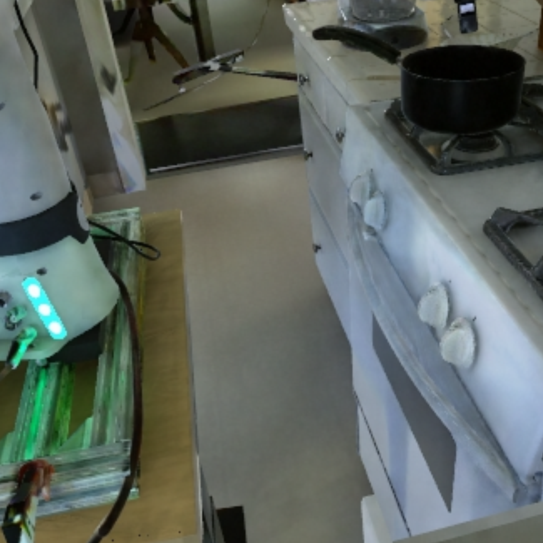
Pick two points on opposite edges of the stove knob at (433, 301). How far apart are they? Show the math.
True span ≈ 5.4 cm
Endpoints: (433, 284), (433, 327)
Apparent span = 327 - 284 = 43 px
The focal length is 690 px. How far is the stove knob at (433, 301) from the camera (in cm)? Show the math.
Depth = focal length · true span / apparent span = 690 · 5.4 / 43 = 86.7 cm
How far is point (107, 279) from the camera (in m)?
0.778
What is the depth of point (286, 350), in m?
2.095
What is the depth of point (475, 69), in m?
1.122
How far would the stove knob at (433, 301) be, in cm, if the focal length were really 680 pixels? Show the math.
Depth = focal length · true span / apparent span = 680 · 5.4 / 43 = 85.4 cm
